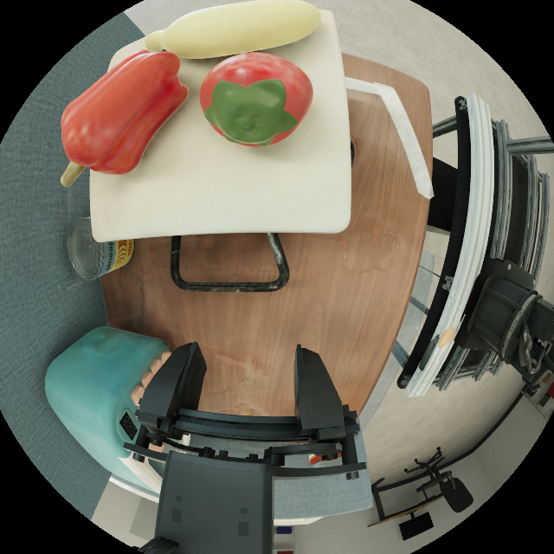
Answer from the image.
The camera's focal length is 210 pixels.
Centering the tool tip on the yellow banana calls for a sideways translation of 18 mm left.
In the pointing direction, the distance still to close between the jaws and the yellow banana is 29 mm.
From the end effector fingertips to the spot at (281, 134) it is 105 mm.
Horizontally, the spot at (200, 285) is offset from the gripper to the left.
Right now, the spot at (340, 214) is 86 mm from the gripper tips.
To be level with the spot at (200, 285), the gripper must still advance 67 mm.
